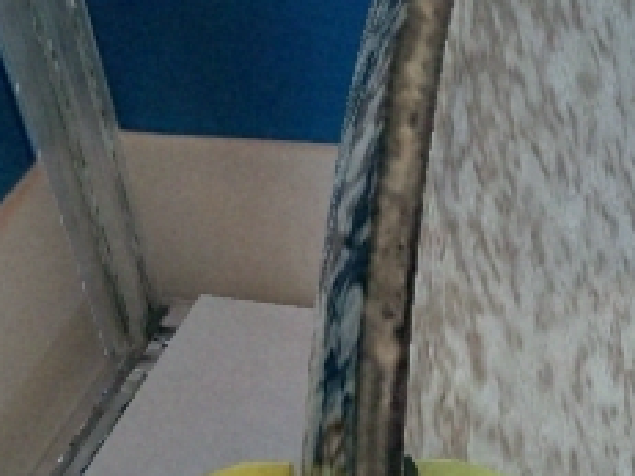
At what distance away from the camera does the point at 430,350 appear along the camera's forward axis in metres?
0.129

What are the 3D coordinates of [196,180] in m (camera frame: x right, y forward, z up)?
(-0.078, 0.929, 0.037)

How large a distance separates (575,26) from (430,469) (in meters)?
0.084

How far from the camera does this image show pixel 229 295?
38.78 inches

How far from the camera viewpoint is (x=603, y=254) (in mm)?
174

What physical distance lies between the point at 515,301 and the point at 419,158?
0.180ft

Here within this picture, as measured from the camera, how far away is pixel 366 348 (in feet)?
0.304

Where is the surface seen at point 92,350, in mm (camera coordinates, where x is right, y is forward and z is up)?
(-154, 984, -77)

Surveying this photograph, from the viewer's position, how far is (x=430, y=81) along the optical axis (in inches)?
3.89

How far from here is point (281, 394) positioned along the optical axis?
89.2 centimetres

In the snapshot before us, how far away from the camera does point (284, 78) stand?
0.853 m

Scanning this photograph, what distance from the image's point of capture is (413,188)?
96mm

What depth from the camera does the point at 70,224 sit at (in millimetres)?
940

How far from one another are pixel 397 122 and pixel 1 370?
2.684 feet

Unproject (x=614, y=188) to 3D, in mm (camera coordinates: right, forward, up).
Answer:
(37, 180, 6)
